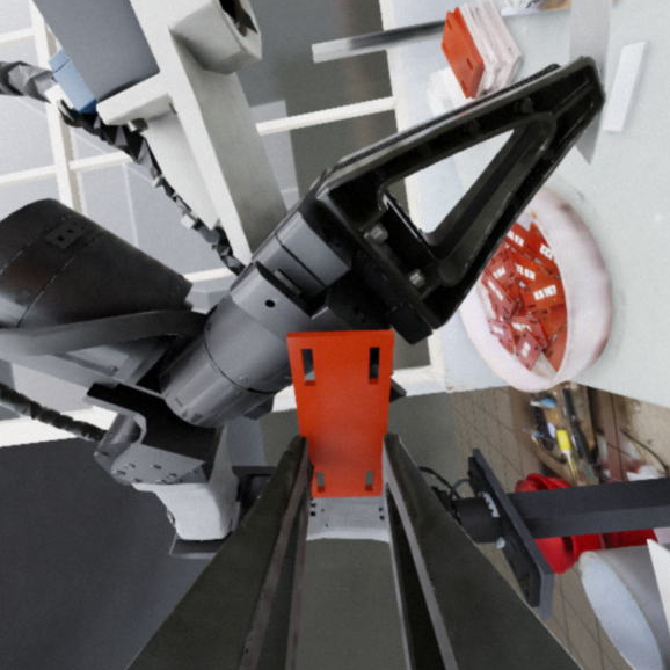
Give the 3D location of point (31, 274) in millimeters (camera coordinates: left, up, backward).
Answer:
(102, 21, -98)

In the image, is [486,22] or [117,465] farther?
[486,22]

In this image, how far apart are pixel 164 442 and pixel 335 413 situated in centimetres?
11.6

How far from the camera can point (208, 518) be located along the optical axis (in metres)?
0.297

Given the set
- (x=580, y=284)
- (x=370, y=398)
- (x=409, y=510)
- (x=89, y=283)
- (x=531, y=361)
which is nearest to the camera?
(x=409, y=510)

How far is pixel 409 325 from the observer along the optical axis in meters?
0.101

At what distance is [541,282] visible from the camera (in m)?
0.261

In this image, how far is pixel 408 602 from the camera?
0.241 ft

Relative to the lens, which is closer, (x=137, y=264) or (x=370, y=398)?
(x=370, y=398)

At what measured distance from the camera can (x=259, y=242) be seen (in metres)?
0.098

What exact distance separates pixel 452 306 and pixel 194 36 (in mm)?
105

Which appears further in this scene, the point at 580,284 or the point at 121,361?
the point at 580,284

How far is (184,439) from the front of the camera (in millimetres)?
162

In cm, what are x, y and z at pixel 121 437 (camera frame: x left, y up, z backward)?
(11.6, -5.5, -16.0)

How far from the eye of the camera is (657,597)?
68.5cm

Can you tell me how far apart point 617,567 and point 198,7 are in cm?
124.1

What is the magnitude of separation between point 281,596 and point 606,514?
57.6 centimetres

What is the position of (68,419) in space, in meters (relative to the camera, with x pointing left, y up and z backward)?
(0.194, -0.061, -0.216)

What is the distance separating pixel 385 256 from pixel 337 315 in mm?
27

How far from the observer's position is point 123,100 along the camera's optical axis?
0.074 m

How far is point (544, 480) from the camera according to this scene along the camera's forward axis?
1135 mm

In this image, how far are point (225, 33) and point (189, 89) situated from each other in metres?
0.016

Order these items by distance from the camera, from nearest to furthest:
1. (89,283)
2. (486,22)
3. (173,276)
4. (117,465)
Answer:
(89,283)
(173,276)
(117,465)
(486,22)
